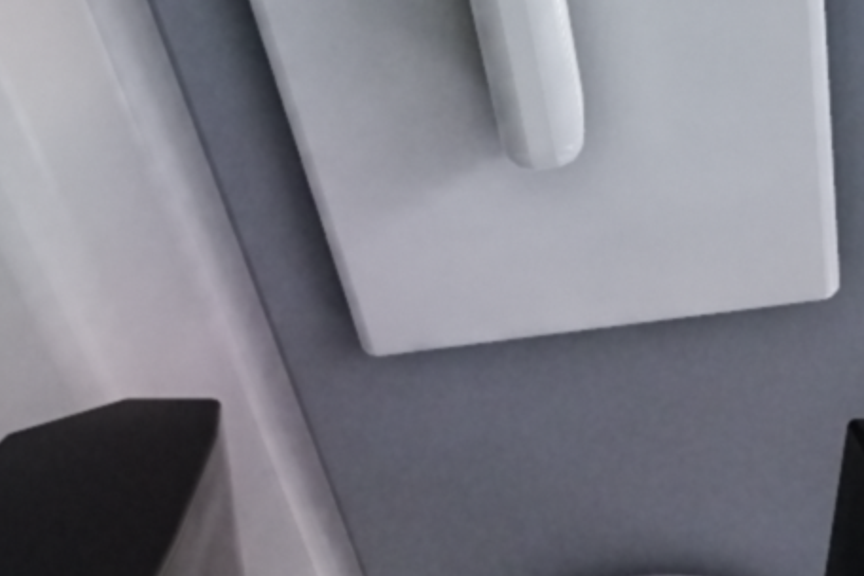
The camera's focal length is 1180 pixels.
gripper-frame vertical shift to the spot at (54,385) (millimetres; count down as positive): 13
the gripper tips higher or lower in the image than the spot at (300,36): lower
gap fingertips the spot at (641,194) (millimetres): 37
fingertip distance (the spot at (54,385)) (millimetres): 55
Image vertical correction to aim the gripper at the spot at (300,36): up
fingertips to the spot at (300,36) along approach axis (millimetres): 35
